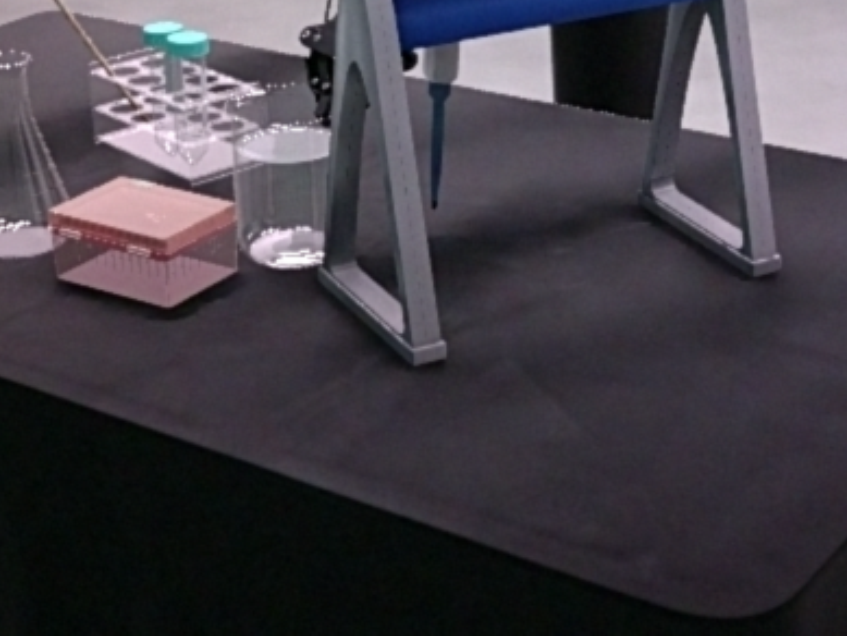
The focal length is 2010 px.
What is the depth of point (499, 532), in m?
1.137
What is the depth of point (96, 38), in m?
2.064
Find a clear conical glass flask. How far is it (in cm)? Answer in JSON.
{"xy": [22, 184], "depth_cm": 150.7}
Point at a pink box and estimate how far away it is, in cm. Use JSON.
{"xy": [131, 218], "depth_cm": 145.0}
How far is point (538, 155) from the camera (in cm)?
171.3
